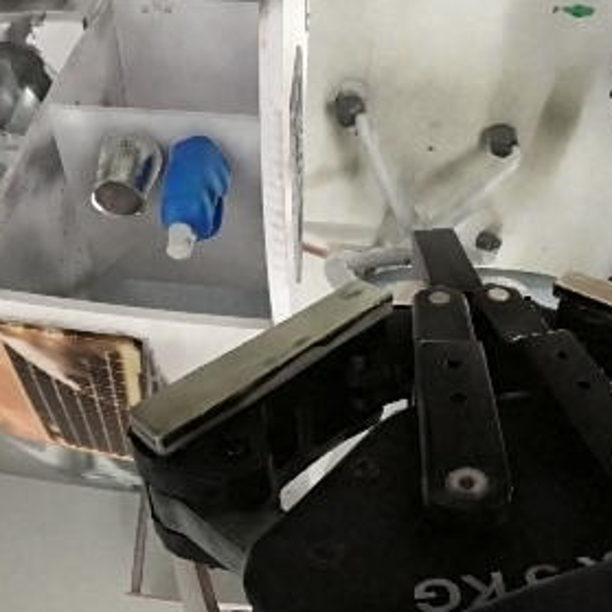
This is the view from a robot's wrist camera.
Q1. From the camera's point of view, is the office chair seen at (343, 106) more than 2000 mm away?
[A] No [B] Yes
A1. A

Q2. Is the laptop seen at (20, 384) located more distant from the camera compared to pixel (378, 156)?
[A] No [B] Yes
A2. A

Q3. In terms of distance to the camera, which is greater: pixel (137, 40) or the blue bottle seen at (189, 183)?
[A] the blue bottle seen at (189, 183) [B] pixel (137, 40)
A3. B

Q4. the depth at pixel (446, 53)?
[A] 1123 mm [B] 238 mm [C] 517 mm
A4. A

